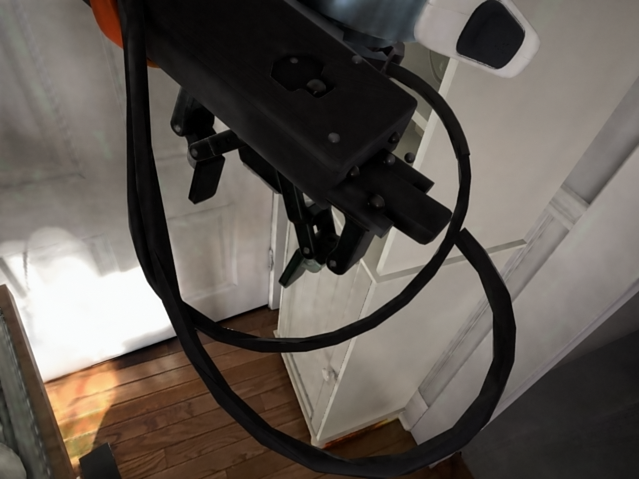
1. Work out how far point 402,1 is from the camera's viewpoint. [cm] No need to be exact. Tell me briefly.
Maybe 15 cm.
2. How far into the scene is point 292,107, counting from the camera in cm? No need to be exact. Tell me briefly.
That's 11 cm.
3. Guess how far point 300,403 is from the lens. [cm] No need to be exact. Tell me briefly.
Roughly 122 cm.
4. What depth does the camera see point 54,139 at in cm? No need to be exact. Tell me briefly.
The depth is 78 cm.
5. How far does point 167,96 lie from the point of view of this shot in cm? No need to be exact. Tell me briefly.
The camera is 82 cm from point 167,96.
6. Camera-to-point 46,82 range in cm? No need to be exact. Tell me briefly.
The camera is 71 cm from point 46,82.
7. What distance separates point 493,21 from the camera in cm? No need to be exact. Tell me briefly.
Roughly 17 cm from the viewpoint.
